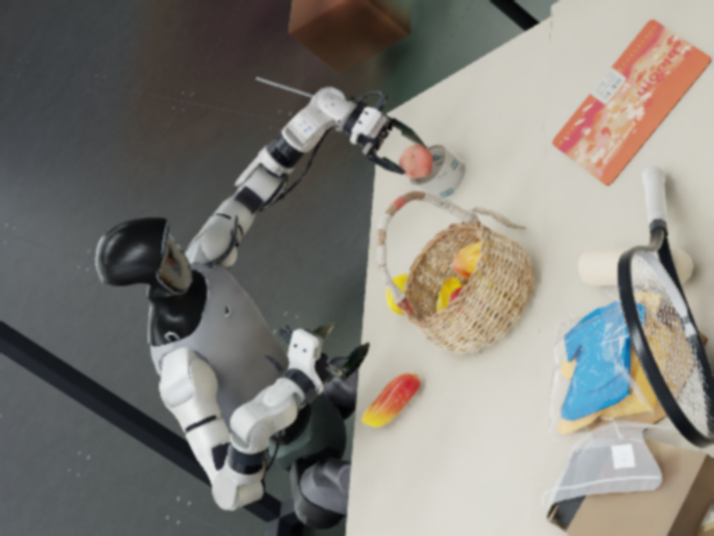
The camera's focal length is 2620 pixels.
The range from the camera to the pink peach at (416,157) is 4.48 meters.
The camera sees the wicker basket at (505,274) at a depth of 4.27 meters.
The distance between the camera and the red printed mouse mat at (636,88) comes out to 4.30 meters.
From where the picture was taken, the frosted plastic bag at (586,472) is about 3.84 meters away.
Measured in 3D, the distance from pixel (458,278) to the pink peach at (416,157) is 0.25 meters.
